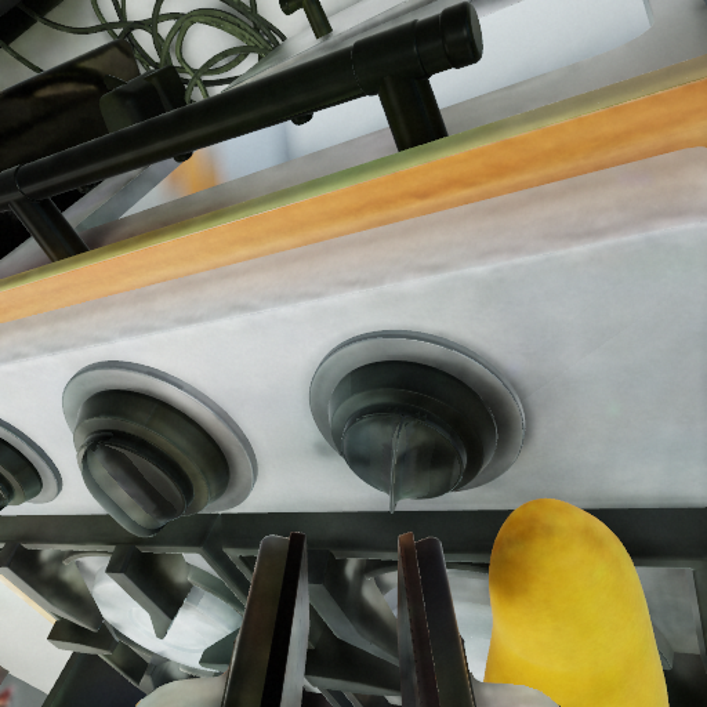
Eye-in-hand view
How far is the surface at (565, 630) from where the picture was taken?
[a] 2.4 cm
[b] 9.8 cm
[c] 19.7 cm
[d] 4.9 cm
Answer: b
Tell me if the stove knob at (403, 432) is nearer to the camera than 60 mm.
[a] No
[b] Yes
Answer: a
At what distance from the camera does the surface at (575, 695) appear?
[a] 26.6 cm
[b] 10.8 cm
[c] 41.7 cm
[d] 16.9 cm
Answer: b
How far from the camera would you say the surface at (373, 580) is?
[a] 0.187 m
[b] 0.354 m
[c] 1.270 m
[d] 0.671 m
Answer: a
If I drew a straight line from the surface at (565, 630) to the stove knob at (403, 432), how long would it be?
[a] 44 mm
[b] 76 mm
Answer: a
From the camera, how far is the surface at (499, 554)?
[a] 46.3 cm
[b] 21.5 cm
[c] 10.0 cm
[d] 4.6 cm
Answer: c
